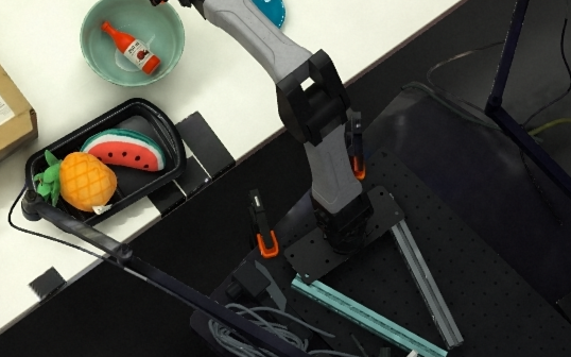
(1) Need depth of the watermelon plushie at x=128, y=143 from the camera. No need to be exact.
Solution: I'd estimate 14ft.
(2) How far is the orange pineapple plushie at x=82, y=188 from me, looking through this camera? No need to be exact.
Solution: About 14ft from the camera.
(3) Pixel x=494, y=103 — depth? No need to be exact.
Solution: The camera is 13ft from pixel x=494, y=103.
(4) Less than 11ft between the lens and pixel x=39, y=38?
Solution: No
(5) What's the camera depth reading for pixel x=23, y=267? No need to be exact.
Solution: Looks like 14ft.
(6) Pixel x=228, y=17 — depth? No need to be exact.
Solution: About 13ft from the camera.
